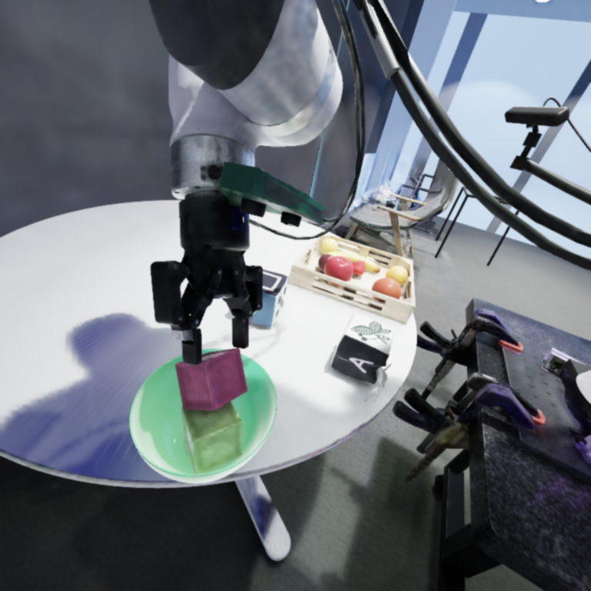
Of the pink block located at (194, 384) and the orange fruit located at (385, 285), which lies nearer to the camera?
pink block
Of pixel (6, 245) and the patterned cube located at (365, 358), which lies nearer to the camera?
patterned cube located at (365, 358)
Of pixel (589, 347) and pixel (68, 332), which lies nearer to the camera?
pixel (68, 332)
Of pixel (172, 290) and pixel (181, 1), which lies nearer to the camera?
pixel (181, 1)
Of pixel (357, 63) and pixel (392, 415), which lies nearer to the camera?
pixel (357, 63)
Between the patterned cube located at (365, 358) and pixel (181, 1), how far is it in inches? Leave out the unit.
16.7
